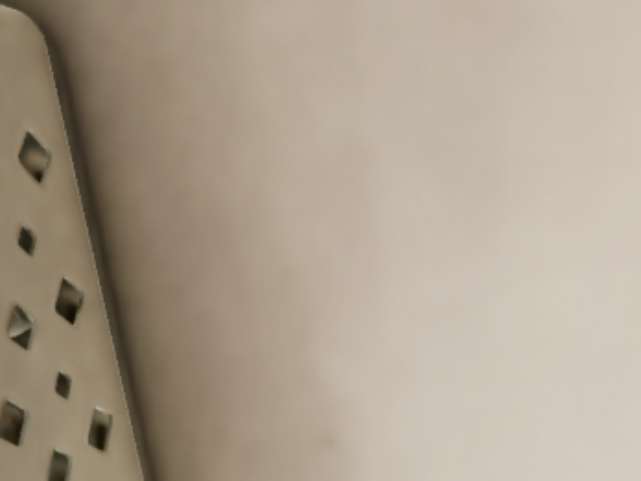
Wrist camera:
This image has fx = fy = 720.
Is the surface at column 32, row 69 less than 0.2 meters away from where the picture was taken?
yes

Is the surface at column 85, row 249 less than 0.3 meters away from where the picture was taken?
yes

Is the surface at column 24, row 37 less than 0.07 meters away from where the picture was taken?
no

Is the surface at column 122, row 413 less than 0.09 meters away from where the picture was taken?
no

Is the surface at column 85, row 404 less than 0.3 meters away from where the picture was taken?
yes

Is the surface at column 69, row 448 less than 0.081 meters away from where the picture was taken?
no

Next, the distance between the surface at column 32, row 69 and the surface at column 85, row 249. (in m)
0.030 meters

